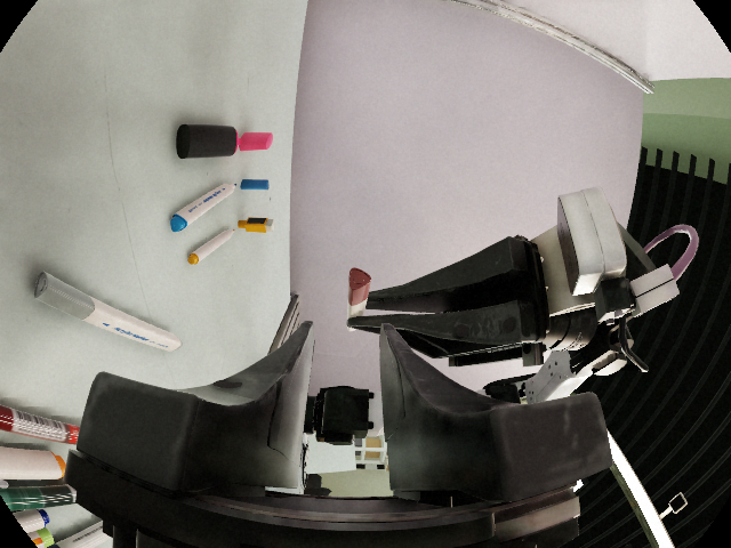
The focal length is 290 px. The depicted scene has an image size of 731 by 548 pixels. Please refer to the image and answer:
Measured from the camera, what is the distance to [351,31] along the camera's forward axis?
1.526 feet

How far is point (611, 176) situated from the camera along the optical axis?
576 millimetres

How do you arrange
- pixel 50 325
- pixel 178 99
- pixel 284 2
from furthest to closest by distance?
pixel 284 2, pixel 178 99, pixel 50 325

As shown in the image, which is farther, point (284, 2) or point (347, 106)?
point (347, 106)

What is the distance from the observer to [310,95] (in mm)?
521

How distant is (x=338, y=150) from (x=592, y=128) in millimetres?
648

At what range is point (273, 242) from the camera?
0.45 m

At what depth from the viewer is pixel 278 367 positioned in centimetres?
8.6

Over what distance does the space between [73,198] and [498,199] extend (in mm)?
697

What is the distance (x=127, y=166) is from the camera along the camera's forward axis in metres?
0.12

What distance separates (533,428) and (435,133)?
0.62 m

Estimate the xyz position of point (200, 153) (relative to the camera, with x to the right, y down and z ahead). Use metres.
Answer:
(-0.119, -0.087, 0.177)

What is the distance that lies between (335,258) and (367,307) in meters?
0.45

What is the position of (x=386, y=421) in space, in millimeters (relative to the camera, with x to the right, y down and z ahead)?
(9, 62, 113)

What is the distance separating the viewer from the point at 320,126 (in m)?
0.55

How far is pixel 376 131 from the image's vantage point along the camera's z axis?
0.56 m

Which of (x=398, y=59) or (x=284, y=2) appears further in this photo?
(x=398, y=59)
